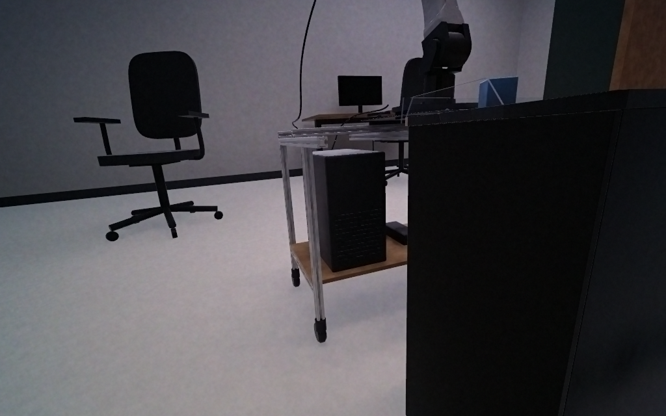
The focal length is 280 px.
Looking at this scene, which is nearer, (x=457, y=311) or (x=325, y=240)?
(x=457, y=311)

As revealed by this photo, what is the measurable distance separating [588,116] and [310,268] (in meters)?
0.655

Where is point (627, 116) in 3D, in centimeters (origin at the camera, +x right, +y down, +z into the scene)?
(20.0, -6.2, 18.9)

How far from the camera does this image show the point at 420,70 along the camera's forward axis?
0.593 metres

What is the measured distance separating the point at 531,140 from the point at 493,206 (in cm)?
7.2

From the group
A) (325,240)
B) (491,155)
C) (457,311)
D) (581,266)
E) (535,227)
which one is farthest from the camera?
(325,240)

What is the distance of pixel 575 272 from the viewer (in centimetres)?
21.9

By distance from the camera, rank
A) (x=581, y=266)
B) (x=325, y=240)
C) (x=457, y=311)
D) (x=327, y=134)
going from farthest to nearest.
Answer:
(x=325, y=240) → (x=327, y=134) → (x=457, y=311) → (x=581, y=266)

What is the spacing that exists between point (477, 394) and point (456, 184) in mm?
257

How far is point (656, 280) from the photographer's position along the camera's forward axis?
0.838 feet

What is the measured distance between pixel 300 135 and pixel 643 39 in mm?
565

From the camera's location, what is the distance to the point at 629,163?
202 mm

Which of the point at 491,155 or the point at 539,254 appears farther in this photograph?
the point at 491,155

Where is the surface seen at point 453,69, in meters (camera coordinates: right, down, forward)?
(0.254, -0.292, 0.587)

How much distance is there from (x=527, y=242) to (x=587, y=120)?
10.9 centimetres

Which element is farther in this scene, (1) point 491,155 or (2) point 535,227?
(1) point 491,155

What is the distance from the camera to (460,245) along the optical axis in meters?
0.332

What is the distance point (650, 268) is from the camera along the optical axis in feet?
0.810

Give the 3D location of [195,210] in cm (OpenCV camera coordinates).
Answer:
(-91.8, 2.0, 186.4)

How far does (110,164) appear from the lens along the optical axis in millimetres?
1527

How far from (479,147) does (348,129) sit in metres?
0.459

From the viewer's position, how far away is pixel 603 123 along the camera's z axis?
190mm

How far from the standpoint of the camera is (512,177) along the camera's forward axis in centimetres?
25.8
